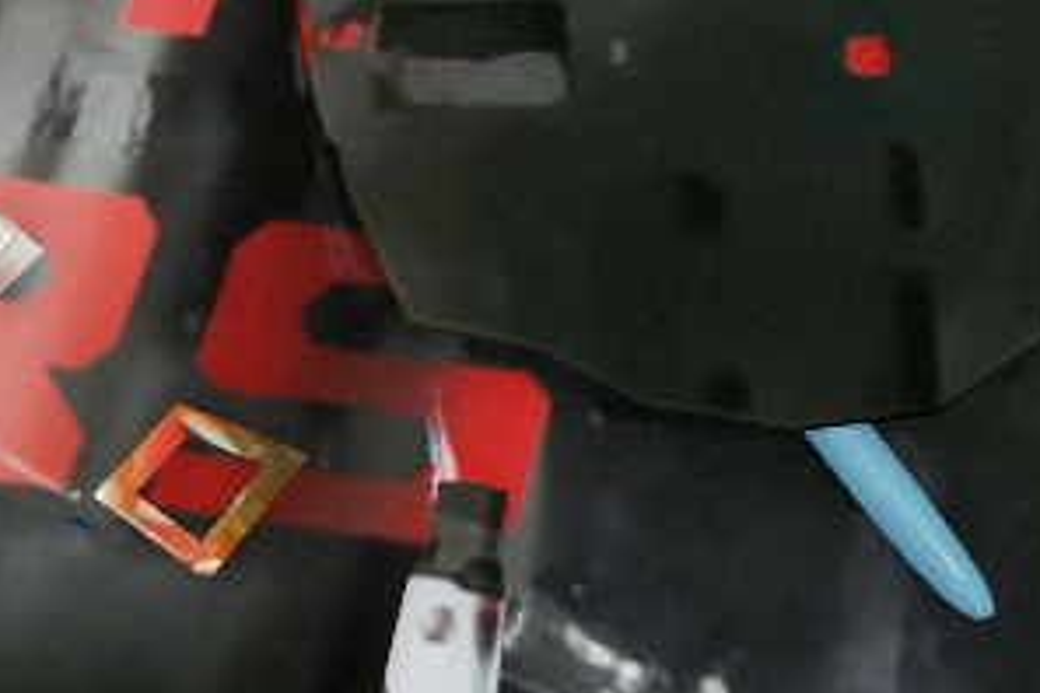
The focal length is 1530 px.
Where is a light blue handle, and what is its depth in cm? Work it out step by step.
Location: (905, 519)
Edge pixels: (835, 427), (986, 615)
Size in pixels = sqrt((986 - 835)^2 + (615 - 427)^2) = 241 px
Real size: about 3.5 cm
Distance from the camera = focal length * real size / size in pixels = 1530 * 3.5 / 241 = 22.2 cm
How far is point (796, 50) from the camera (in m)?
0.252
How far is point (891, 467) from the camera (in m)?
0.229
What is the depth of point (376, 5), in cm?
25.1
